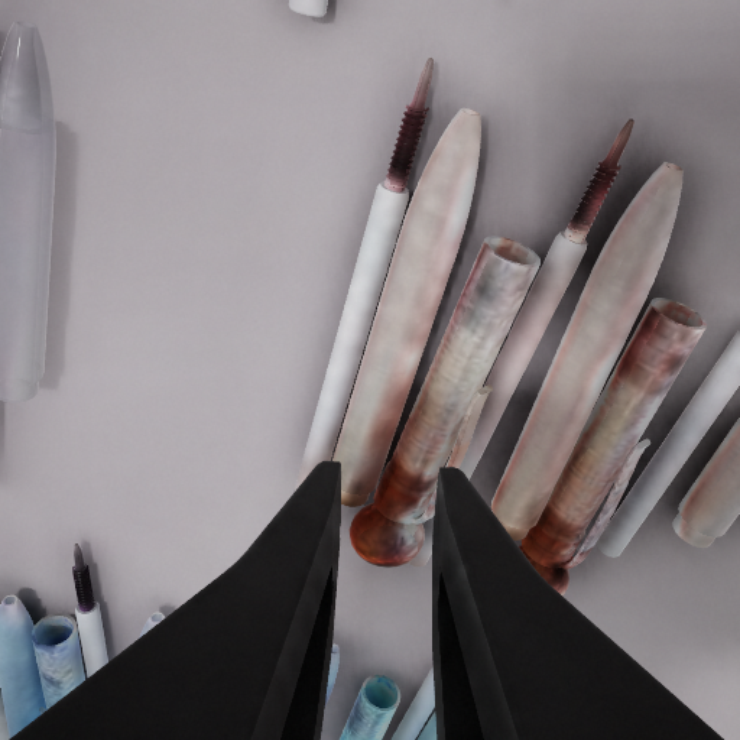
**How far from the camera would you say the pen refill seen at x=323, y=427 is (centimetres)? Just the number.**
16.6

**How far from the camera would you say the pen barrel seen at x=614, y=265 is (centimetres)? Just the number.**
14.0

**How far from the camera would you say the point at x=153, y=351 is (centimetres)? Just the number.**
16.4

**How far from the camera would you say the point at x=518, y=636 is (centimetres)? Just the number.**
6.7

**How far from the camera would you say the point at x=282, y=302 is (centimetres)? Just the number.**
15.7

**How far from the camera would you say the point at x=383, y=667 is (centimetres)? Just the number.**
21.9

